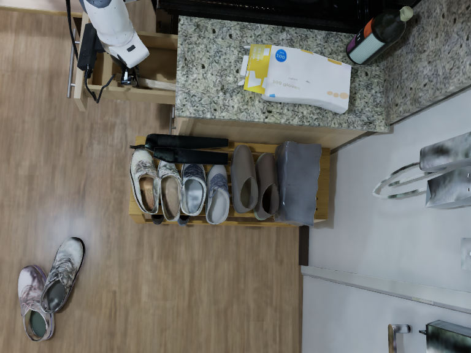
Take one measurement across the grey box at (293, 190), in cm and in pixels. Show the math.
Actual size ≈ 27.6 cm
Edges: (291, 224), (298, 143)
Apparent size = √((298 - 291)² + (224 - 143)²) = 81 px
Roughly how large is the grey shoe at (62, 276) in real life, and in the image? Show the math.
Actual size ≈ 31.5 cm
Edges: (49, 313), (77, 237)
Apparent size = √((77 - 49)² + (313 - 237)²) = 81 px
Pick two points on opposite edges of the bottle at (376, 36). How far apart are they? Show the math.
Actual size ≈ 8.4 cm
Edges: (365, 25), (387, 48)
Apparent size = √((387 - 365)² + (48 - 25)²) = 32 px
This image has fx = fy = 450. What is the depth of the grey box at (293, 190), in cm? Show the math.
Depth = focal length · actual size / apparent size = 450 · 27.6 / 81 = 153.3 cm
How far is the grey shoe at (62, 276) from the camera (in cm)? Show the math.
Depth = focal length · actual size / apparent size = 450 · 31.5 / 81 = 175.0 cm
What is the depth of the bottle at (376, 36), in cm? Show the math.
Depth = focal length · actual size / apparent size = 450 · 8.4 / 32 = 118.1 cm
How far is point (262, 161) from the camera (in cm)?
157.4
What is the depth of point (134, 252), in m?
1.96
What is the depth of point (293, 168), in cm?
150.2
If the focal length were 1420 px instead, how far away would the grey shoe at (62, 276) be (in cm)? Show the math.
Depth = focal length · actual size / apparent size = 1420 · 31.5 / 81 = 552.2 cm
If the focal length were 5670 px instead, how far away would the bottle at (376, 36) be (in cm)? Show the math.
Depth = focal length · actual size / apparent size = 5670 · 8.4 / 32 = 1488.4 cm
